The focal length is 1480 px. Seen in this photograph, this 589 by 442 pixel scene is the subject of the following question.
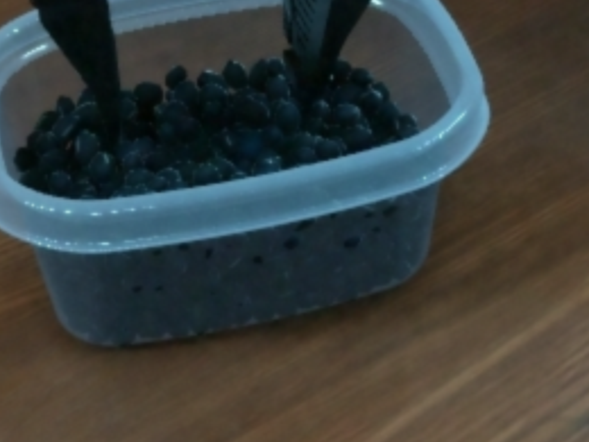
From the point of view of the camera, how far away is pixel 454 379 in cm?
47.2

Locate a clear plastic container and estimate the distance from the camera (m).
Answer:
(87,257), 0.448 m

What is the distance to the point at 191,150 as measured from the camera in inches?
19.99

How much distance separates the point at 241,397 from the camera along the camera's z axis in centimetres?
47.0

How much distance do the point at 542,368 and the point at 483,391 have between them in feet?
0.07

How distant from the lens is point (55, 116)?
0.51m

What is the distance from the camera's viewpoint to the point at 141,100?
0.52 meters

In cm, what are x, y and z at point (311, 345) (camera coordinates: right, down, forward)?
(0.6, 4.1, 48.6)

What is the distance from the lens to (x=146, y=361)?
1.585ft

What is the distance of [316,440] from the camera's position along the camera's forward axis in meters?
0.46

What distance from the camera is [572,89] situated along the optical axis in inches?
22.93

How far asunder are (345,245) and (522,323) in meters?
0.07

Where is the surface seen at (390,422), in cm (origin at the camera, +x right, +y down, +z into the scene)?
(3.0, 6.3, 46.0)

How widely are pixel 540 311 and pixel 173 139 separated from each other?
13.7 cm
